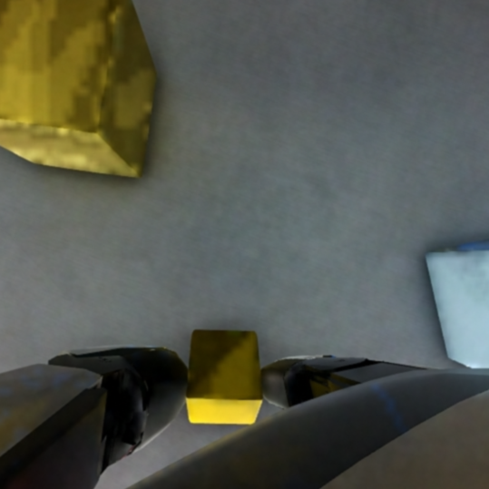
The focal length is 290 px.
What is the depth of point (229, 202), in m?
0.158
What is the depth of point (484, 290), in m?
0.125
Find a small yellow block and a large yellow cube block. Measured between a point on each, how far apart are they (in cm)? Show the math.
Small yellow block: at (225, 389), depth ≈ 10.6 cm
Large yellow cube block: at (23, 70), depth ≈ 10.0 cm
Offset across the image ≈ 13.5 cm
Depth offset = 10.6 - 10.0 = 0.6 cm
Straight-line distance = sqrt(offset across the image^2 + depth offset^2) = sqrt(13.5^2 + 0.6^2) = 13.5 cm
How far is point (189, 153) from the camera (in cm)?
15.9
